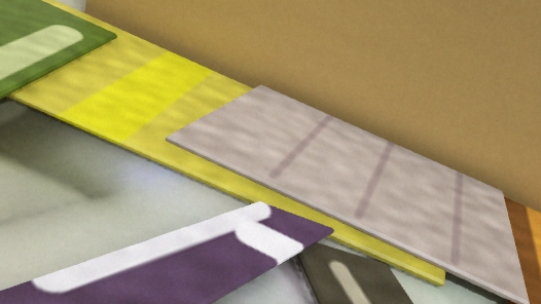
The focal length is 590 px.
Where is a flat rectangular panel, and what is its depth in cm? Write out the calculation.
Location: (392, 211)
Edge pixels: (214, 110), (517, 251)
Apparent size = √((517 − 214)² + (251 − 110)²) = 334 px
Actual size ≈ 13.3 cm
Distance from the camera = focal length × actual size / apparent size = 590 × 13.3 / 334 = 23.5 cm
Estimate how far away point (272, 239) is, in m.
0.182
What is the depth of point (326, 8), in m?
0.266
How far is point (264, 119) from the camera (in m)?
0.255
